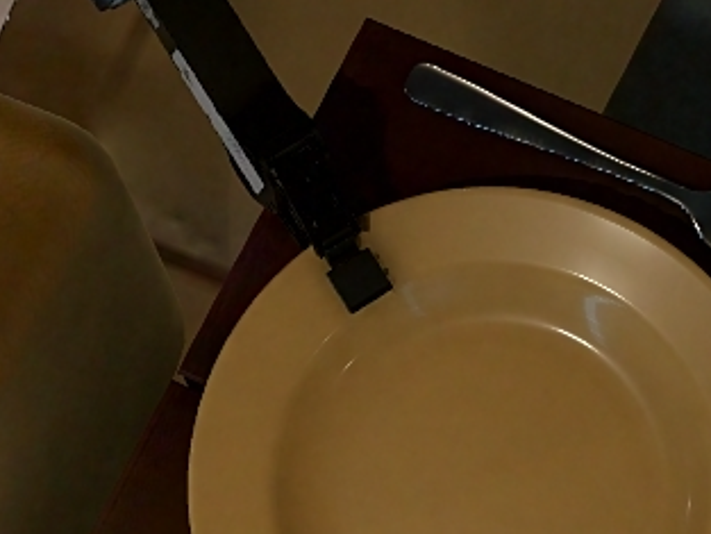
Q1. The surface at [448, 110] is how far from the camera?
A1. Roughly 1.57 metres.

Q2. Estimate how far from the lens the surface at [253, 310] is.
A2. Roughly 1.48 metres.

Q3. How far back from the lens is the surface at [369, 462]?
A3. Roughly 1.49 metres.

Q4. What's the depth of the surface at [303, 428] in this frame?
A4. Roughly 1.48 metres.

Q5. Report the depth value at the surface at [391, 423].
A5. Roughly 1.49 metres.

Q6. How far from the camera would you say the surface at [684, 205] is?
A6. Roughly 1.54 metres.

Q7. Along the viewing direction, how far away is the surface at [430, 466]?
A7. Roughly 1.48 metres.

